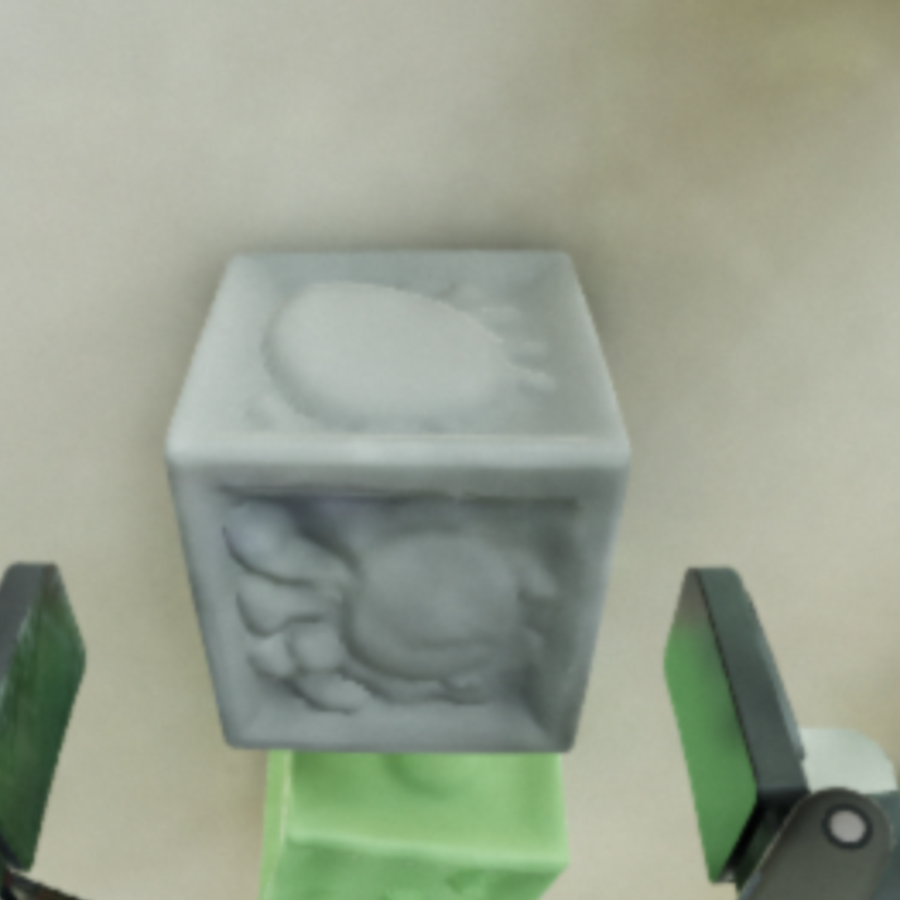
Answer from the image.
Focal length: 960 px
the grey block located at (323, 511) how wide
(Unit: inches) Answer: 2 inches
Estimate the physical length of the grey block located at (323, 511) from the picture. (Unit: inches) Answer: 3 inches
